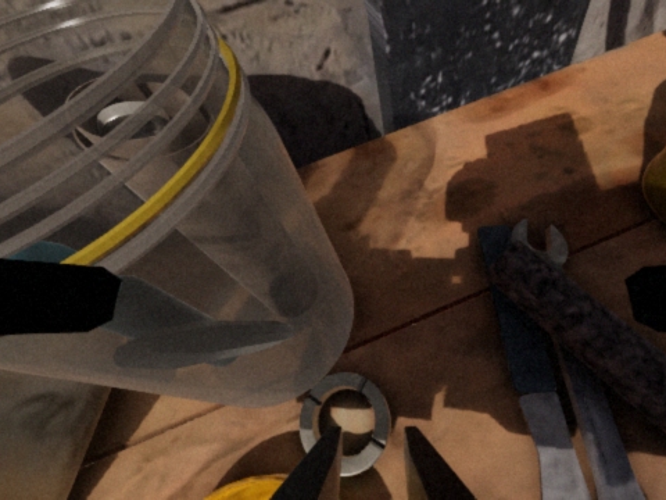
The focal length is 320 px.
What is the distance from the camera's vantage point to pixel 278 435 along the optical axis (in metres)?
0.153

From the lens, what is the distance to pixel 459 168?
204 millimetres

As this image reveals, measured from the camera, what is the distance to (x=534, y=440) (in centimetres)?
12.0

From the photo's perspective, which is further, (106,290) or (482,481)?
(482,481)

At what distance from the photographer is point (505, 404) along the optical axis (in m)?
0.132

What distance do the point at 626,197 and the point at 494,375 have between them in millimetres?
134

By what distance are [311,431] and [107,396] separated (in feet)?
0.374

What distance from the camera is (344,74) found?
0.298 meters

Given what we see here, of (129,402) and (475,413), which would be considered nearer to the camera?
(475,413)

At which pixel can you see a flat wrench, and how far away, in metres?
(532, 375), 0.130 metres

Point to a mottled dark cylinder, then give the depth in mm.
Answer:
(540, 285), 121 mm

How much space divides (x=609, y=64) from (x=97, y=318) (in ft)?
1.113

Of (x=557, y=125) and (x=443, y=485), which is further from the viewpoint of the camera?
(x=557, y=125)

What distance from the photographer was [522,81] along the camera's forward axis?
0.304 meters

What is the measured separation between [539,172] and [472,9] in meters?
0.155

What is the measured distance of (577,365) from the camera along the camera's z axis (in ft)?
0.406

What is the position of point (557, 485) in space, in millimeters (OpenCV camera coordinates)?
(88, 91, 112)

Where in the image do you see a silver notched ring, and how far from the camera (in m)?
(346, 378), 0.147 m

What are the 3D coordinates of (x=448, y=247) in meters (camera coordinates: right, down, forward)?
(0.070, -0.001, 0.177)

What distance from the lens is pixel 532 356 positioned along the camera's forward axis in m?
0.134
